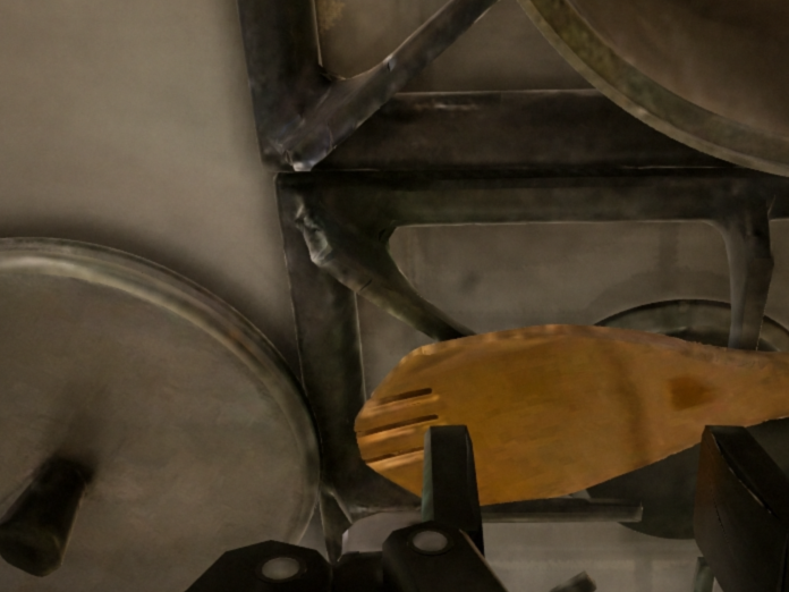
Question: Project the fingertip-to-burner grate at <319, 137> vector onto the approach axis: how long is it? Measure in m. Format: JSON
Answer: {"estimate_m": 0.093}

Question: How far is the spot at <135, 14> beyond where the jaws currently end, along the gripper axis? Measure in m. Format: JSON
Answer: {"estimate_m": 0.115}

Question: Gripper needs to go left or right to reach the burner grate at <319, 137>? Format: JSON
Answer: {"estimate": "left"}

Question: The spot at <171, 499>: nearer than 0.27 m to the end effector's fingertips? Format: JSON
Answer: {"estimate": true}

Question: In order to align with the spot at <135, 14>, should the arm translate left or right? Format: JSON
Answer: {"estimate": "left"}

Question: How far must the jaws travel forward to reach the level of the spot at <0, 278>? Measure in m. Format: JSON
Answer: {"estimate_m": 0.115}

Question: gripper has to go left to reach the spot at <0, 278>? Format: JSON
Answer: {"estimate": true}

